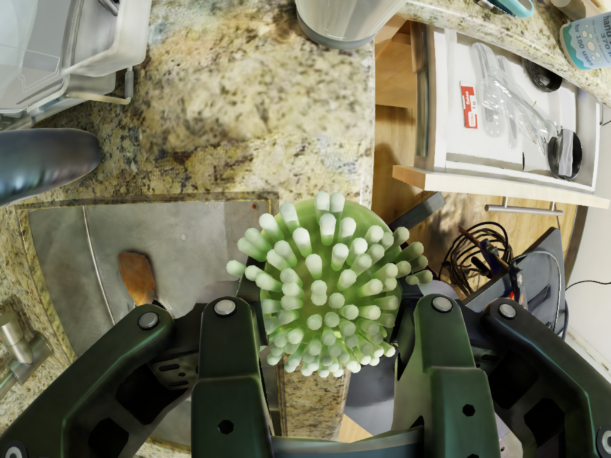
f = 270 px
**Question:** How far is the clear plastic packaging near [499, 86] from where the picture was taken (inches)?
**Answer:** 11.4 inches.

**Question:** How far is the green scrub brush near [314, 294] from where the picture was taken (inches)?
**Answer:** 2.6 inches.

**Question:** How far is the wooden spatula near [141, 271] from where the picture was taken (inches)?
**Answer:** 16.6 inches.

